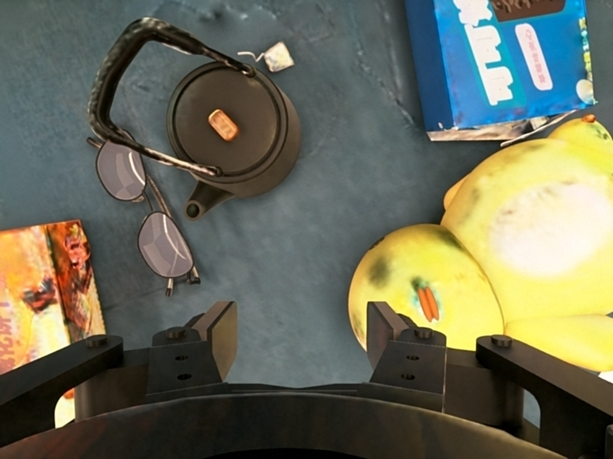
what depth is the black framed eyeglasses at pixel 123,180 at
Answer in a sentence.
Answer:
The black framed eyeglasses at pixel 123,180 sit about 11.4 inches away.
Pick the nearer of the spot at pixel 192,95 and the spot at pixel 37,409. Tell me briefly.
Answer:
The spot at pixel 37,409, by the look of it.
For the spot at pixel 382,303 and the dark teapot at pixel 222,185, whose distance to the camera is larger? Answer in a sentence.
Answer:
The dark teapot at pixel 222,185 is further away.
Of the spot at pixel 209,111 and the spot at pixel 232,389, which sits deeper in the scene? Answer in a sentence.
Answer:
The spot at pixel 209,111 is farther.
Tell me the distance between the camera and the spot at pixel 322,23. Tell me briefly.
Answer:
11.8 inches from the camera.
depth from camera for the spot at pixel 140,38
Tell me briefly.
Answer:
Approximately 8.6 inches.
